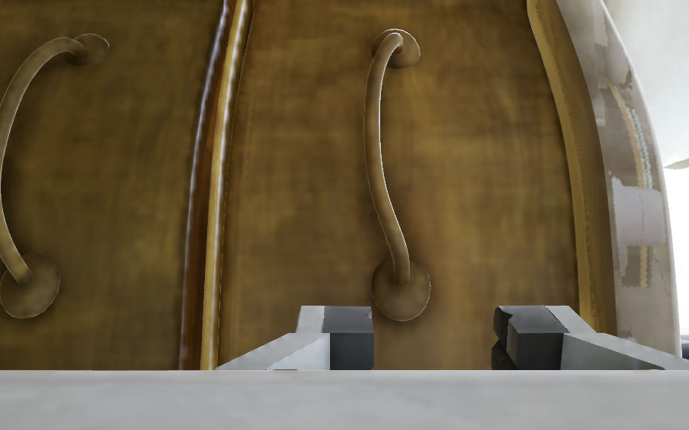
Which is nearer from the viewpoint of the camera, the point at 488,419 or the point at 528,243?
the point at 488,419

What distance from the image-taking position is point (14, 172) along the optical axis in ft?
0.633

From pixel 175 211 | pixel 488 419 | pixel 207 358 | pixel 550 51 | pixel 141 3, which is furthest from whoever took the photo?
pixel 141 3

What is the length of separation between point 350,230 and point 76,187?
0.089 metres

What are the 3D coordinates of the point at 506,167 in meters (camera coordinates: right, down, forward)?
(0.051, -0.015, 0.190)

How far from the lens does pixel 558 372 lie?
2.95 inches

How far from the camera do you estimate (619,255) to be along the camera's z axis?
16.7cm

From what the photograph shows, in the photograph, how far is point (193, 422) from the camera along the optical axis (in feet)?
0.204

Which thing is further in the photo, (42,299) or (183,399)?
(42,299)

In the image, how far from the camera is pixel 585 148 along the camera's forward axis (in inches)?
7.29

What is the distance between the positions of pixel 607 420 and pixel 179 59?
7.72 inches

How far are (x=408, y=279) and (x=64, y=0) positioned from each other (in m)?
0.181

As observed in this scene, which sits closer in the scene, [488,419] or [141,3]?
[488,419]

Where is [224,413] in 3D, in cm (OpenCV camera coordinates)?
(-1.3, 2.1, 6.4)

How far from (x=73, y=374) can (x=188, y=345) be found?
124 millimetres

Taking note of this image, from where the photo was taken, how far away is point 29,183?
19.2 cm

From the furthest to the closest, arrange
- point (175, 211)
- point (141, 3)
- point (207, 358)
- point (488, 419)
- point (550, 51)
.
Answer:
point (141, 3) > point (550, 51) > point (175, 211) > point (207, 358) > point (488, 419)

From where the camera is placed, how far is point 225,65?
19.7cm

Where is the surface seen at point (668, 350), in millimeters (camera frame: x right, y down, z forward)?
(88, 37, 161)

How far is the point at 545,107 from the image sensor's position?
7.93 inches

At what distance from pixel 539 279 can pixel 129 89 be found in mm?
152

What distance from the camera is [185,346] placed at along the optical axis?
19.1 centimetres

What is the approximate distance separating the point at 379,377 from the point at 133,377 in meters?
0.030
